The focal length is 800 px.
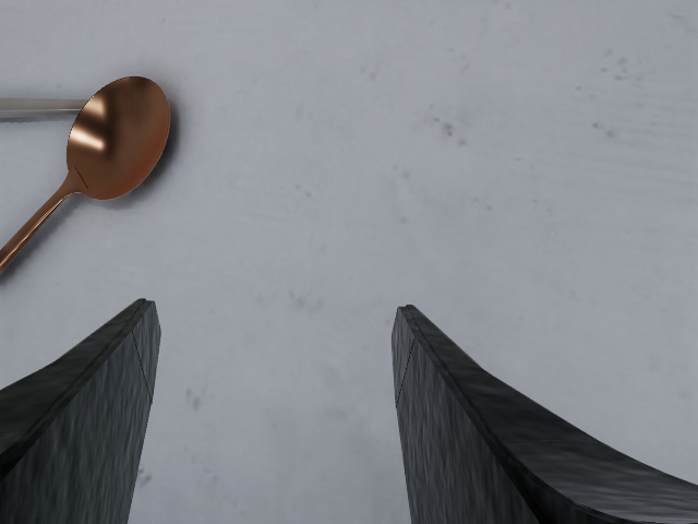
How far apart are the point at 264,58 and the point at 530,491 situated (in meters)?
0.248

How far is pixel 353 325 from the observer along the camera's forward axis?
0.259m

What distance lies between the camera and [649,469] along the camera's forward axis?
0.256 ft

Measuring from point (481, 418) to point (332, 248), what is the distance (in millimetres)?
179

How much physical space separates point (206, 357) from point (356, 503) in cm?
7.5

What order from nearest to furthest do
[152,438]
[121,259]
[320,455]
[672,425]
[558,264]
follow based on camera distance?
[672,425] < [558,264] < [320,455] < [152,438] < [121,259]

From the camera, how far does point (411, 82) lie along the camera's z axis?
0.269 m

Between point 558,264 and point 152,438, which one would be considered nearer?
point 558,264

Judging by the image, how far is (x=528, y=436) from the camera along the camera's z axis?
8.7cm

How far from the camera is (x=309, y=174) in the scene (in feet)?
0.915

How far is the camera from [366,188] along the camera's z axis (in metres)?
0.268

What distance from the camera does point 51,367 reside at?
10.4cm

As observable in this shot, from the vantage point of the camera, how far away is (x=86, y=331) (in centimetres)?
30.8

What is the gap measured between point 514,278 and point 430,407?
0.430 feet

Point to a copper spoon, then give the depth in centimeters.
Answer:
(128, 105), 31.6 centimeters

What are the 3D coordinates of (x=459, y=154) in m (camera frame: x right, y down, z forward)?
(0.035, -0.034, 0.256)

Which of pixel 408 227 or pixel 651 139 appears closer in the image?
pixel 651 139

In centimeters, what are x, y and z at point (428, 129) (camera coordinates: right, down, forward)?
(2.6, -4.3, 26.2)
